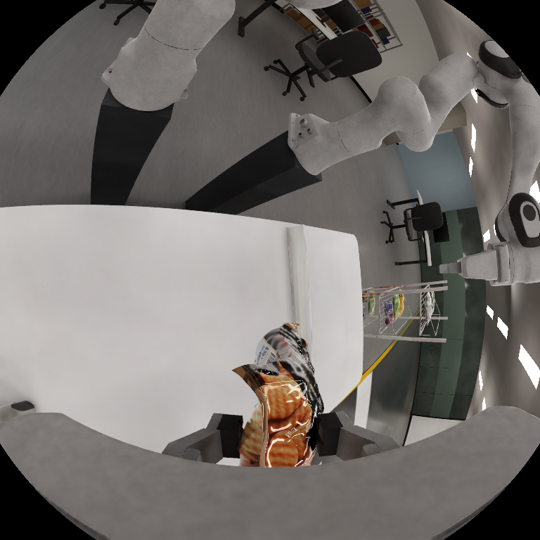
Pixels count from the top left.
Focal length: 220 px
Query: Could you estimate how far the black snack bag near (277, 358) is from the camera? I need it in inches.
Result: Approx. 6.3 inches
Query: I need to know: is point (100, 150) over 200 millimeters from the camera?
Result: Yes
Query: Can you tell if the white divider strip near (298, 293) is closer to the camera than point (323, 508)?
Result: No
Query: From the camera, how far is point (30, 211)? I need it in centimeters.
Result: Approx. 16.2 centimeters
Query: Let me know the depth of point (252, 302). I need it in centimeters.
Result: Approx. 42.9 centimeters
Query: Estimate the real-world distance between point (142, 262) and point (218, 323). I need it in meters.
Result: Approx. 0.165 meters
